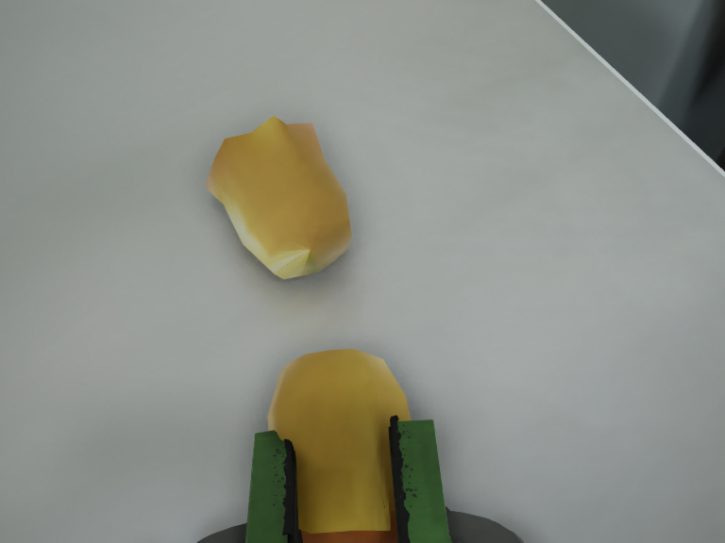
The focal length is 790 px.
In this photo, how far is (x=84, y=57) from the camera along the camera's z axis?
0.242 meters

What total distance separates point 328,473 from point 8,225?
0.392ft

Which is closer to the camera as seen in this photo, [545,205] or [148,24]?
[545,205]

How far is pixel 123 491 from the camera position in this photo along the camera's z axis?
0.172 m

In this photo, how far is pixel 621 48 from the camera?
53.5cm

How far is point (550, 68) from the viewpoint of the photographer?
0.235 meters

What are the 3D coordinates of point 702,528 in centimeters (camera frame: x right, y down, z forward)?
(7.1, 5.4, 16.5)

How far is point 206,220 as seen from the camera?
0.209 metres

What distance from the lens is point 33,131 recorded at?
0.743ft

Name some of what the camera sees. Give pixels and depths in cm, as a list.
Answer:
- dumpling (281, 172): 18.5 cm

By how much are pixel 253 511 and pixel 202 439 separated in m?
0.049

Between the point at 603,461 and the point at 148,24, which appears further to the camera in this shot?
the point at 148,24

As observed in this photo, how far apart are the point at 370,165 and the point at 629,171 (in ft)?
0.231

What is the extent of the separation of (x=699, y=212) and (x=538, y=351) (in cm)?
6.1

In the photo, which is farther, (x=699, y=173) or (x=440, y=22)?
(x=440, y=22)

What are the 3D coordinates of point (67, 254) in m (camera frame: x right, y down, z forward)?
(-0.076, -0.005, 0.204)

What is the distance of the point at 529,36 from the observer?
242mm

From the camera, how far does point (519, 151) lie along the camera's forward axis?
21.8 centimetres
